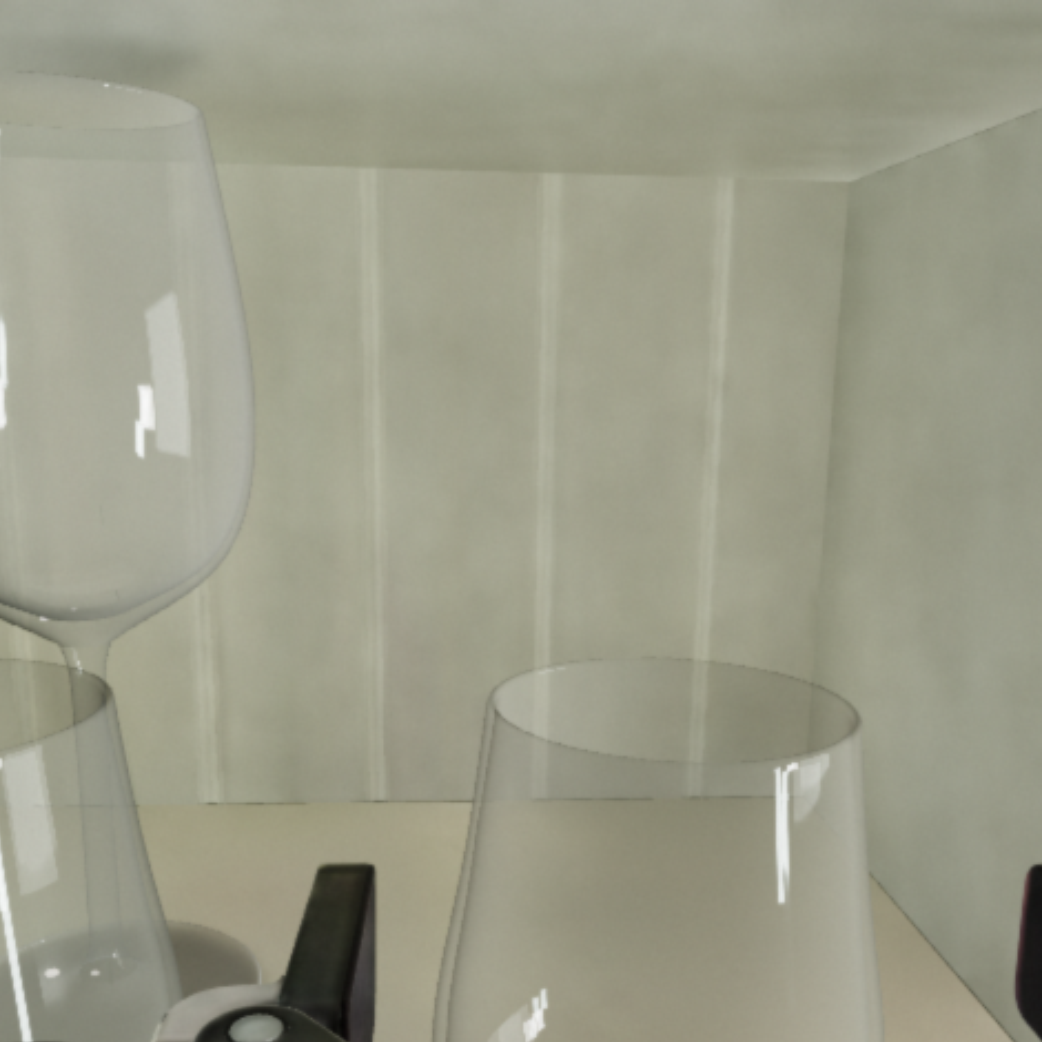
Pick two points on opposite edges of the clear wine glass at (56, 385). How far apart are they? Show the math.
True size: about 12.5 cm
Endpoints: (56, 73), (56, 642)
Size in the image = 642 - 73 = 569 px
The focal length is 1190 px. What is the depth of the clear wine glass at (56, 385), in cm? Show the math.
Distance = focal length * true size / size in the image = 1190 * 12.5 / 569 = 26.1 cm
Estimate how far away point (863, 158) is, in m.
0.39
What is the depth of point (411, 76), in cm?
28.0
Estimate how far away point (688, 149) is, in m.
0.37
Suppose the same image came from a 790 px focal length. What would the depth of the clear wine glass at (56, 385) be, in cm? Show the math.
Distance = focal length * true size / size in the image = 790 * 12.5 / 569 = 17.4 cm
